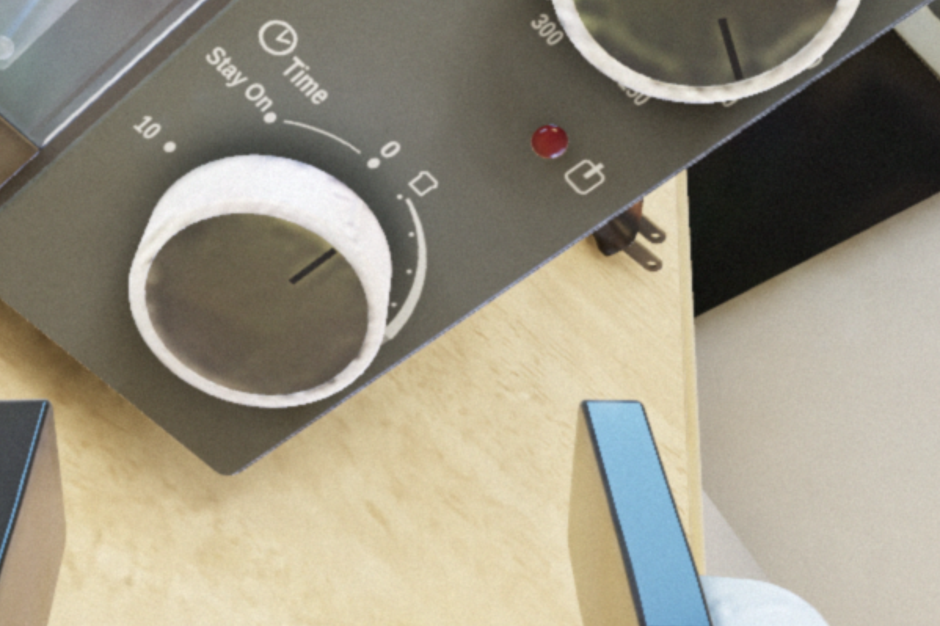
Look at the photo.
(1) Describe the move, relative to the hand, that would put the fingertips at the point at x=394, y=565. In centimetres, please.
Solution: 1.6 to the right, 12.9 down, 11.7 forward
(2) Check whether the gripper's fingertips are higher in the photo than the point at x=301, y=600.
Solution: yes
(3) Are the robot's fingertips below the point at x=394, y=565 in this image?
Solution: no
